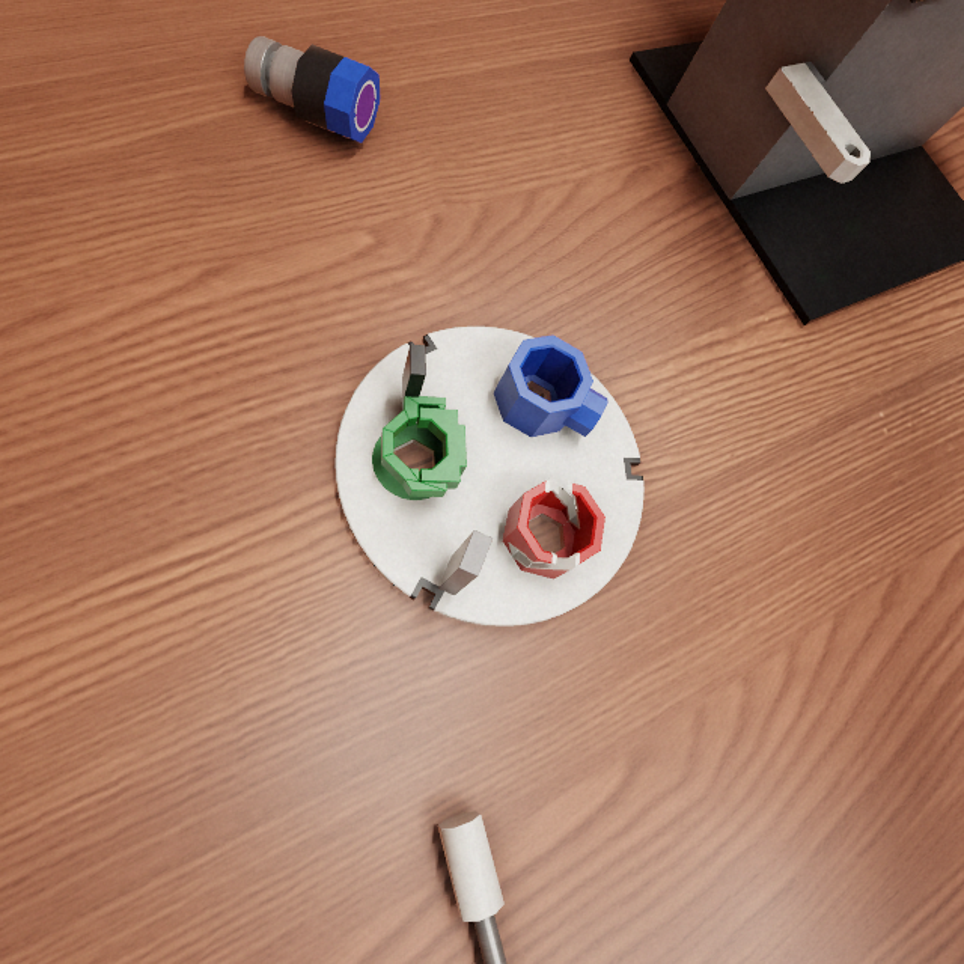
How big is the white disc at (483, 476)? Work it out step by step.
True size ≈ 14.8 cm
Opposite edges: (336, 476), (643, 476)
Size in the image = 643 - 336 = 307 px
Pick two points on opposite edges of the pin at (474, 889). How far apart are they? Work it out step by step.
True size ≈ 1.6 cm
Opposite edges: (454, 895), (498, 884)
Size in the image = √((498 - 454)² + (895 - 884)²) = 45 px
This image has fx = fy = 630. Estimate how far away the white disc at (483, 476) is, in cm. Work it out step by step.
Depth = focal length · true size / size in the image = 630 · 14.8 / 307 = 30.4 cm
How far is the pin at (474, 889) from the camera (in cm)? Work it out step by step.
Depth = focal length · true size / size in the image = 630 · 1.6 / 45 = 22.4 cm
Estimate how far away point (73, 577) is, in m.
0.247
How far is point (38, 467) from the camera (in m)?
0.257
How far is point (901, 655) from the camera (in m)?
0.323
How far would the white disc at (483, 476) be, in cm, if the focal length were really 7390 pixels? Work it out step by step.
Depth = focal length · true size / size in the image = 7390 · 14.8 / 307 = 356.3 cm
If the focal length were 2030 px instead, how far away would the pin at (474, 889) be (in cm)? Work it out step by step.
Depth = focal length · true size / size in the image = 2030 · 1.6 / 45 = 72.2 cm
